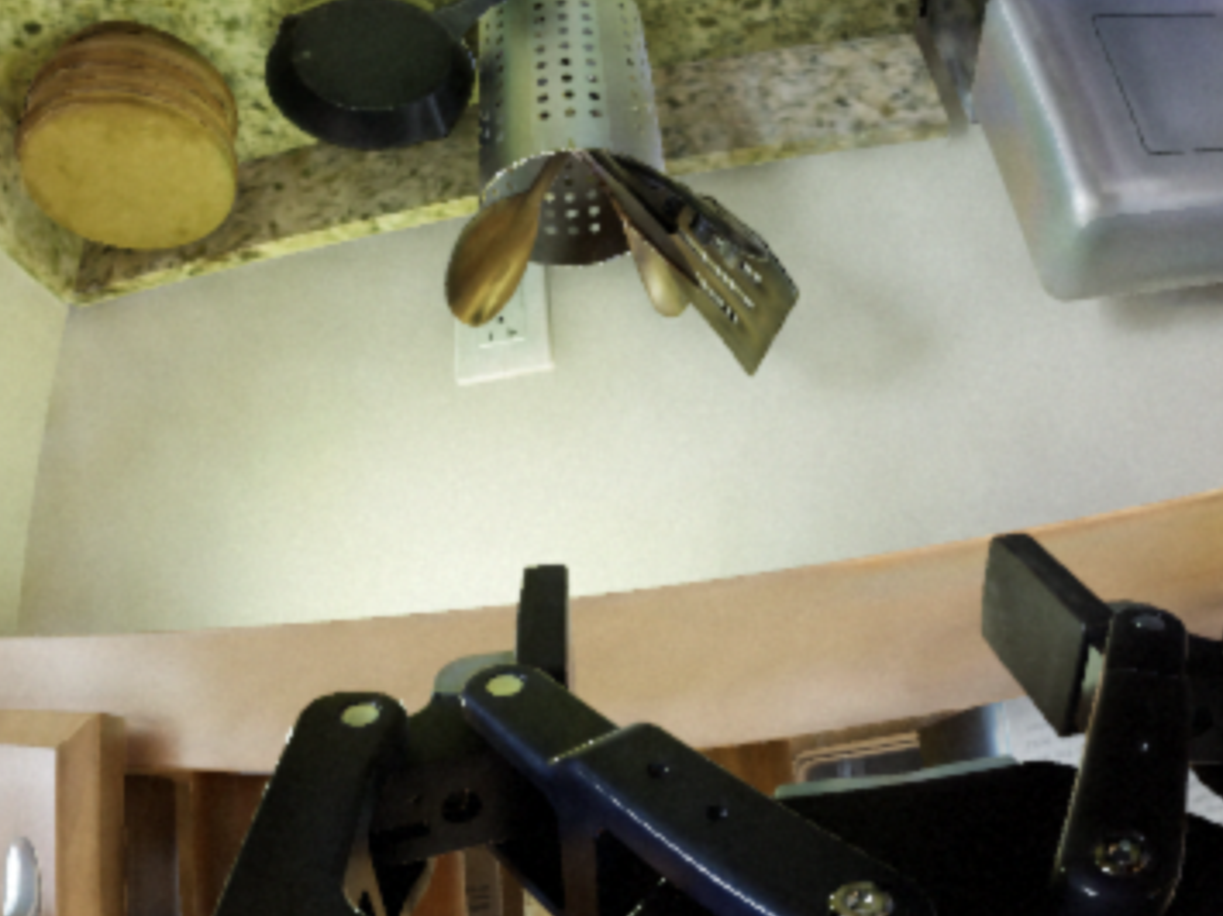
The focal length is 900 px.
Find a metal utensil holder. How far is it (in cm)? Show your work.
Pixel: (611, 15)
Opposite edges: (479, 96), (647, 68)
Span in pixels = √((647 - 479)² + (96 - 68)²) = 170 px
Real span ≈ 11.1 cm
Depth = focal length × real span / span in pixels = 900 × 11.1 / 170 = 58.8 cm
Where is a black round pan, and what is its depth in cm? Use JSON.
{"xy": [315, 74], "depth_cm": 64.2}
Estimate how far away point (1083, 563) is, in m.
0.203
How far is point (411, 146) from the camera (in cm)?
69.0
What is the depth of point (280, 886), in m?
0.074
